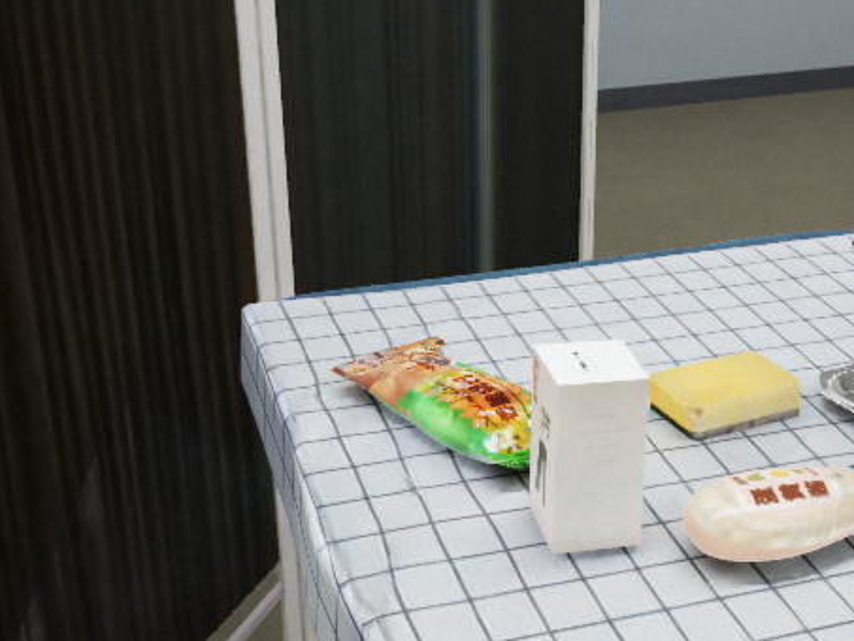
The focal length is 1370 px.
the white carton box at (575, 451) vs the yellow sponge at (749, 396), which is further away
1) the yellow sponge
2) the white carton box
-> 1
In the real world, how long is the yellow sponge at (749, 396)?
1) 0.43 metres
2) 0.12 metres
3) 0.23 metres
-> 2
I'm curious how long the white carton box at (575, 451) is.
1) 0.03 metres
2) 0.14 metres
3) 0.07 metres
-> 2
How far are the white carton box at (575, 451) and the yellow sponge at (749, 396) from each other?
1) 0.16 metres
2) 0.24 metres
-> 2
